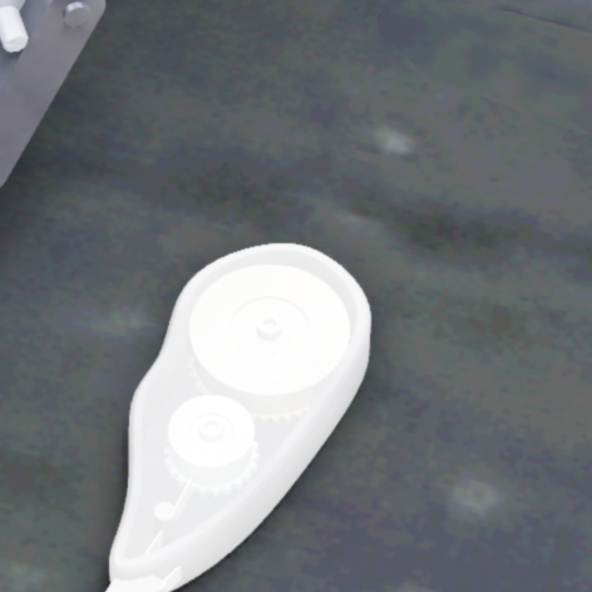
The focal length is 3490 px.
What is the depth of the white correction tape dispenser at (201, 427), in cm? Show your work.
Actual size ≈ 3.7 cm
Opposite edges: (134, 394), (299, 476)
Apparent size = √((299 - 134)² + (476 - 394)²) = 184 px
Distance from the camera = focal length × actual size / apparent size = 3490 × 3.7 / 184 = 70.2 cm
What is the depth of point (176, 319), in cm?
71.0
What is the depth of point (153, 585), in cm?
68.0
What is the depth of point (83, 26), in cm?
65.7
